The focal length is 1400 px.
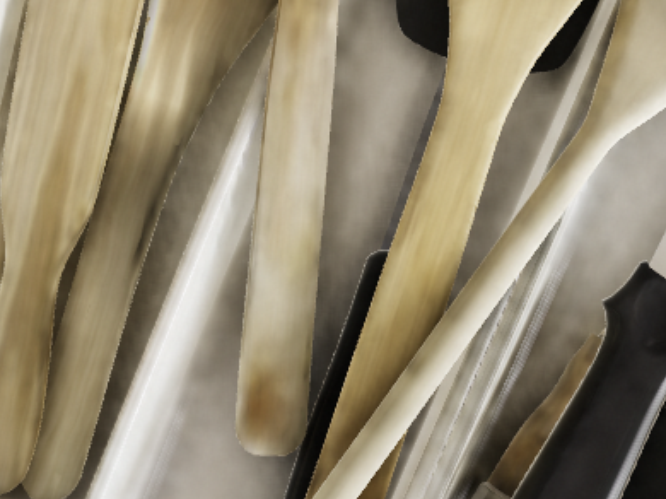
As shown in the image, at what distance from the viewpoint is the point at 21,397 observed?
1.538ft

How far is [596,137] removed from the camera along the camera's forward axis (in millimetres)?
401

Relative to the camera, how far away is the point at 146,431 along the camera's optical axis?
1.481 ft

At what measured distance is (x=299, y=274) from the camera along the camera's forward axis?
1.431 feet

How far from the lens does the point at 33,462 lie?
0.478 meters

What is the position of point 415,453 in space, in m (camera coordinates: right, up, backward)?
(0.027, -0.065, -0.445)

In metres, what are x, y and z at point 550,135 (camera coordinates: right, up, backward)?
(0.069, 0.036, -0.440)

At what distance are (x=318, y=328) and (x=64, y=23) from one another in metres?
0.129

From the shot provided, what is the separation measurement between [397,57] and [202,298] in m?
0.102

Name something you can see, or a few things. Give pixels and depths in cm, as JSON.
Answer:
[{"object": "wooden utensil", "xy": [60, 127], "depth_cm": 44.7}, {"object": "pale wooden spoon", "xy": [642, 67], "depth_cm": 39.8}]

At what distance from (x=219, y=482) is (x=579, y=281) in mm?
140

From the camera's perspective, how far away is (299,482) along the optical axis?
0.447 meters

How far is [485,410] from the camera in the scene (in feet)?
1.488

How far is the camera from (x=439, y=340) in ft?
1.351
